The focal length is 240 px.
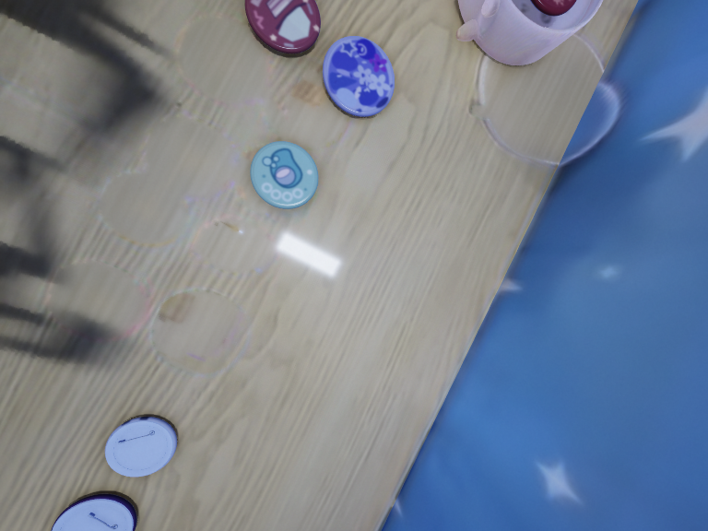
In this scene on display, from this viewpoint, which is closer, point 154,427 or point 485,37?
point 154,427

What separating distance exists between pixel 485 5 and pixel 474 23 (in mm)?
19

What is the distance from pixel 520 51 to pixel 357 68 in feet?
0.473

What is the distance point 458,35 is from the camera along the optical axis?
7.93 inches

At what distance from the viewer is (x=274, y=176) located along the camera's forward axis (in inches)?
6.96

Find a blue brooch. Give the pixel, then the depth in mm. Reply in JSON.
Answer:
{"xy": [291, 174], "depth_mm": 180}

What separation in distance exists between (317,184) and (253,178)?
4.6cm

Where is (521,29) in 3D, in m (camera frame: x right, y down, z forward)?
(0.130, -0.184, 0.186)

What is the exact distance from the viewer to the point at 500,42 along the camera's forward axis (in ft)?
0.659

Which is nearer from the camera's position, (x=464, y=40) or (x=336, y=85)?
(x=336, y=85)

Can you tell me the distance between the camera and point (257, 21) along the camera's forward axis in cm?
16.6

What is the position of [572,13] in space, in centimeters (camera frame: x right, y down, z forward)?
(18.2, -21.0, 19.8)

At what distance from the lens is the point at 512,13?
178mm

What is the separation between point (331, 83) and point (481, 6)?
0.445ft

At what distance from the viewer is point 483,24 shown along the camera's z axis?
196mm

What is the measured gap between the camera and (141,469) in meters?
0.174

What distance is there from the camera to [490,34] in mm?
199
